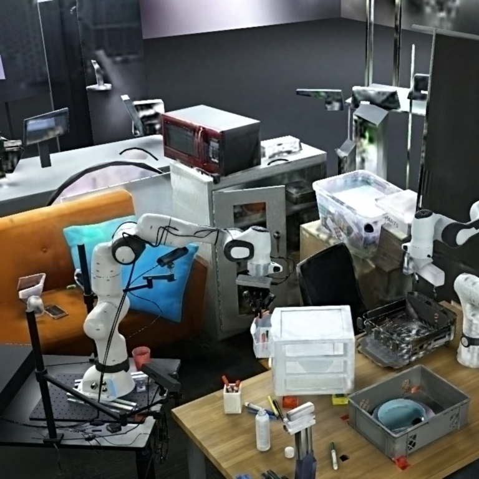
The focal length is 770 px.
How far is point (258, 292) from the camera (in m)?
2.93
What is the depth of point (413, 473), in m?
2.73
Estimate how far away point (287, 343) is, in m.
2.98
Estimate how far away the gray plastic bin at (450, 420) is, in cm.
305.9
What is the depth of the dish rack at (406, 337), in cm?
355.3
